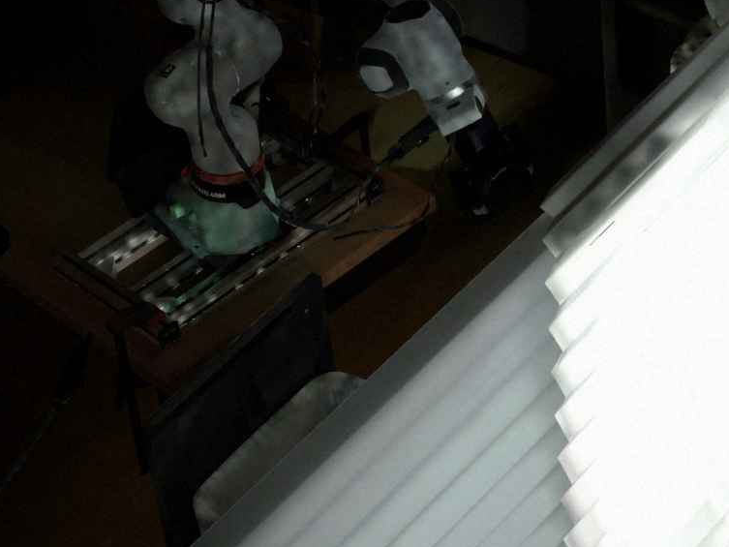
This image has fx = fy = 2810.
**What's the spatial distance between the point at [23, 386] and the point at [318, 333]? [meters] No need to be exact. Leave out the unit.**
1.3

**What's the spatial distance between the point at [658, 44] and the point at [191, 482]? [meters] No need to be exact. Leave out the unit.**
1.8

**What's the spatial distance between the point at [75, 227] and the point at [102, 498]? [meters] No need to be exact. Leave out the unit.**
0.8

**Tell me the distance from the camera to the point at [187, 478]. [meters] No need to be exact. Leave out the unit.**
4.3

